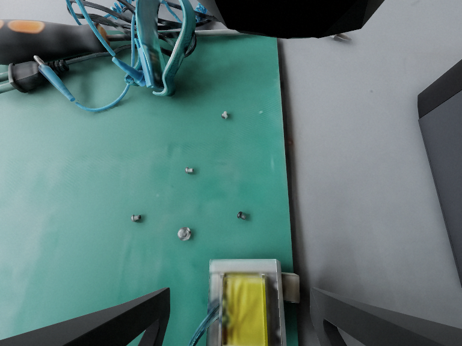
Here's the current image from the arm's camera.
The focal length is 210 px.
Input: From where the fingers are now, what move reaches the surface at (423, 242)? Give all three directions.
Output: Right by 123 millimetres, up by 16 millimetres and forward by 35 millimetres
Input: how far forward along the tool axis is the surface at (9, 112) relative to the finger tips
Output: 71 millimetres
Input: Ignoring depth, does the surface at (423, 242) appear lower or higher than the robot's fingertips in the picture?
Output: Higher
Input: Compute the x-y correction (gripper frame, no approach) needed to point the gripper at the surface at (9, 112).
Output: Left by 187 millimetres and up by 111 millimetres
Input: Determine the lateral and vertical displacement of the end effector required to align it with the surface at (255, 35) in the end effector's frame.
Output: Right by 19 millimetres and up by 192 millimetres
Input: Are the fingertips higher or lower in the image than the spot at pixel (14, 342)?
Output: Higher
